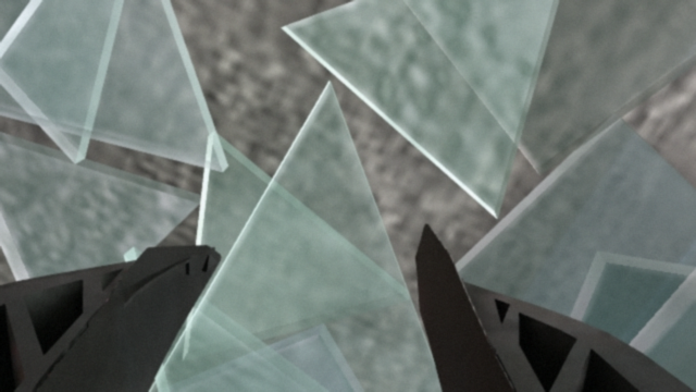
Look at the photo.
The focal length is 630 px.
Compute the depth of the spot at pixel [152, 313] in camera coordinates. Tell me briefly.
=> I'd estimate 97mm.
Distance of the small glass triangle at [465, 57] from the lens? Tell me briefly.
=> 119mm or so.
What is the depth value of the spot at pixel [86, 293]? Tell me briefly.
=> Its depth is about 85mm.
Give the depth of the spot at pixel [591, 384] relative to the camera. Tell me briefly.
=> Around 82mm.
